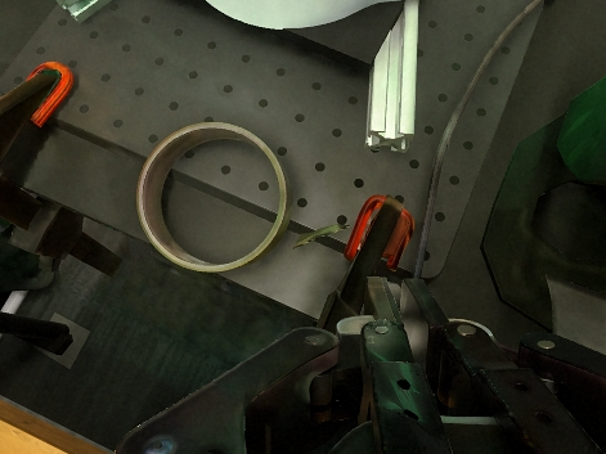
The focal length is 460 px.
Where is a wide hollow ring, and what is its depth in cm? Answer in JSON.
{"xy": [151, 192], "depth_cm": 26.3}
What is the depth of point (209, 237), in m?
0.277
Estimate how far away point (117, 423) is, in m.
1.026
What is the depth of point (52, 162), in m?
0.293
